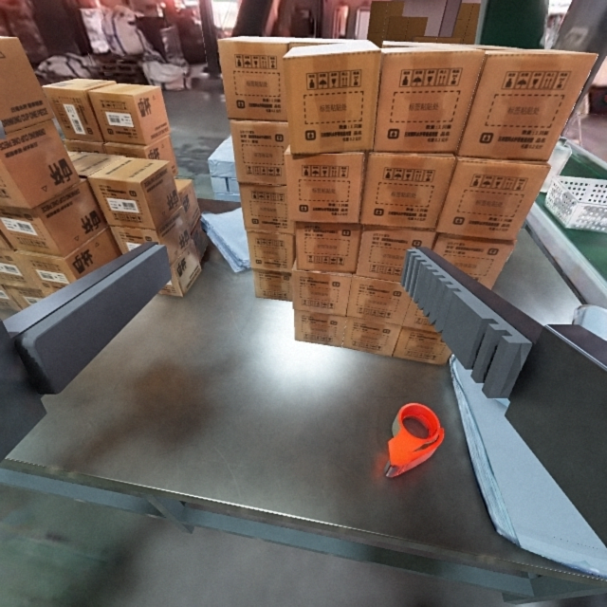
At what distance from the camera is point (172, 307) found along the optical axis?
90.4 centimetres

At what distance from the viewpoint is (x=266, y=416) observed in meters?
0.661

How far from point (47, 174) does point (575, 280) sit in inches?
60.35

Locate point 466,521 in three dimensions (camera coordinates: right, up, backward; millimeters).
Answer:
(283, -379, -529)

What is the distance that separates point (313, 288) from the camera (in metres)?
0.685

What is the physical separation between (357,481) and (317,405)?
0.169 metres

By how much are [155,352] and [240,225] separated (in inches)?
23.26

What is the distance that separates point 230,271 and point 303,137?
2.121 ft

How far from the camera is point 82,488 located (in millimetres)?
1042

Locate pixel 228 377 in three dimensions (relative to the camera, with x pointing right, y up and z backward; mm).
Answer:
(-182, -177, -733)

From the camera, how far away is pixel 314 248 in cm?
61.4

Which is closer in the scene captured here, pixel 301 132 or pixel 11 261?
pixel 301 132

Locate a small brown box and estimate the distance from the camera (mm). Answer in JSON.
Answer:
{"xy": [340, 71], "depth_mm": 405}

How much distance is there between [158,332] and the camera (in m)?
0.832

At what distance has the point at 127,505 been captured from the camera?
101.1 cm

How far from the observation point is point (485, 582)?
889mm

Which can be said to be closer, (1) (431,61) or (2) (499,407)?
(1) (431,61)

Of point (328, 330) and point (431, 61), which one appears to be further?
point (328, 330)
